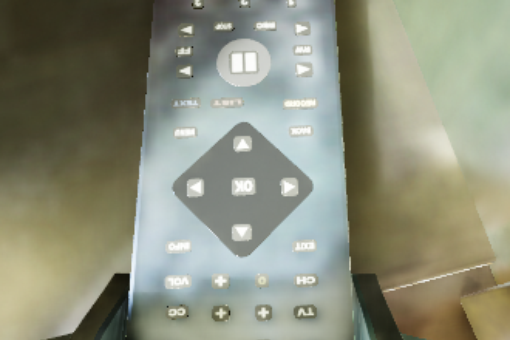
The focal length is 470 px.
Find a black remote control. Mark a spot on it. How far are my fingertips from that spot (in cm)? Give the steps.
Where the fingertips would meet: pixel (247, 295), depth ≈ 13.6 cm
Black remote control: pixel (258, 316), depth ≈ 11.2 cm
Ahead = object depth - fingertip depth = 11.2 - 13.6 = -2.4 cm
Right of the fingertips ≈ 0.4 cm
Down from the fingertips ≈ -0.1 cm
Straight-line distance = sqrt(ahead^2 + right^2 + down^2) = sqrt((-2.4)^2 + 0.4^2 + (-0.1)^2) = 2.4 cm
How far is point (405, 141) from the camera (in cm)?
16.4
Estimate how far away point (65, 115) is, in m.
0.168
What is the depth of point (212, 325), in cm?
11.2
